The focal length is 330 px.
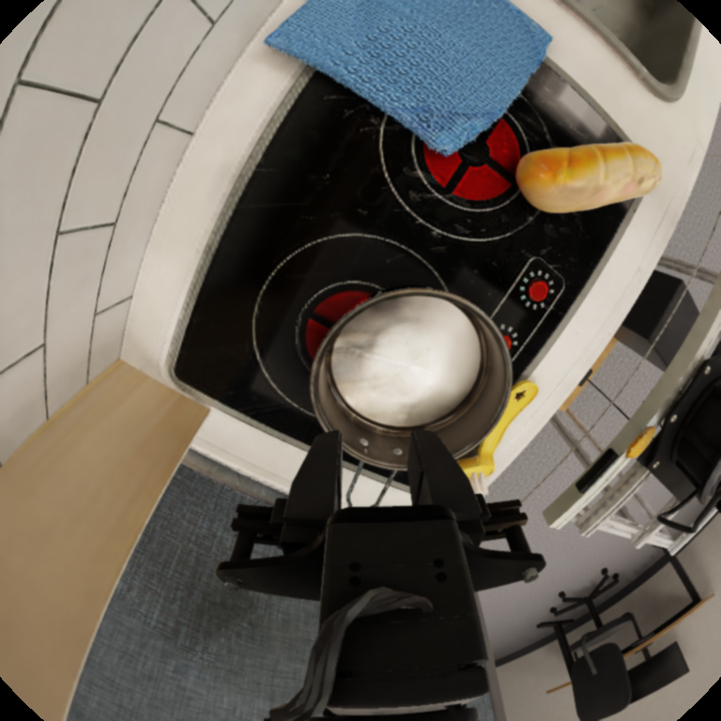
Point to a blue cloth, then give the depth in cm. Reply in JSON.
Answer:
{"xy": [418, 69], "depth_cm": 11.0}

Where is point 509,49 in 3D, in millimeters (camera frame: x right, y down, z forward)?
(74, -154, 100)

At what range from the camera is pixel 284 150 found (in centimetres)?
13.0

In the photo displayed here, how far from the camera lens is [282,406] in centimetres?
18.9

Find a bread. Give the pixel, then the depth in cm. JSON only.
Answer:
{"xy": [558, 174], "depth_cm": 10.9}

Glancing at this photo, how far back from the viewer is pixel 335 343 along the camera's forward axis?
0.17m

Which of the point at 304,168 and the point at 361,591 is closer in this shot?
the point at 361,591

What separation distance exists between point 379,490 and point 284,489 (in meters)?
0.07

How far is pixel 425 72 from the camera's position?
0.11 meters

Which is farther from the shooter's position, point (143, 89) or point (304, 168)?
point (304, 168)

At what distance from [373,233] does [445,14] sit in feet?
0.42

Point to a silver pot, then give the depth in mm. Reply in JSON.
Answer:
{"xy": [370, 367], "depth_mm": 177}

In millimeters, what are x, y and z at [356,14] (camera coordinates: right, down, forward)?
(-2, -164, 95)

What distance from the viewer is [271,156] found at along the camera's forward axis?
0.13 metres

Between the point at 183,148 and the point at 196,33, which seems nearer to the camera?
the point at 196,33

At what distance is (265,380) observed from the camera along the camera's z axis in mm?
181

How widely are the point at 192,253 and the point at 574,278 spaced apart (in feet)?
0.69

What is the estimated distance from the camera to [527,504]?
118.2 centimetres

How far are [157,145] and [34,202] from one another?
6.7 cm

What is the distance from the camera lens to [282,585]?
0.08 metres
